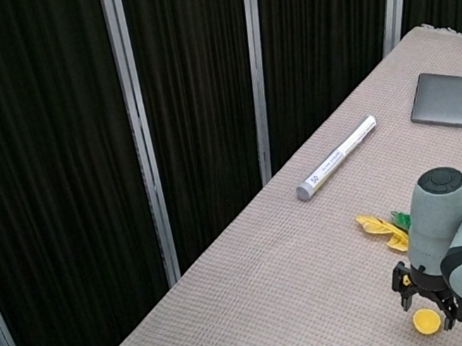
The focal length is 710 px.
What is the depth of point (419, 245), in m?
1.148
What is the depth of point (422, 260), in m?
1.158
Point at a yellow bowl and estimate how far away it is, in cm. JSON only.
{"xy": [421, 320], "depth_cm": 133.0}
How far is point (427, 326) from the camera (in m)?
1.321
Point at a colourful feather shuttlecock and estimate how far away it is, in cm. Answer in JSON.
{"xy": [377, 223], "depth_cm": 151.1}
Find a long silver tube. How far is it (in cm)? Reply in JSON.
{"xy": [329, 166], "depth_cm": 165.3}
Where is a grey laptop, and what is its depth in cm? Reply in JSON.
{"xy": [439, 98], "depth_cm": 186.0}
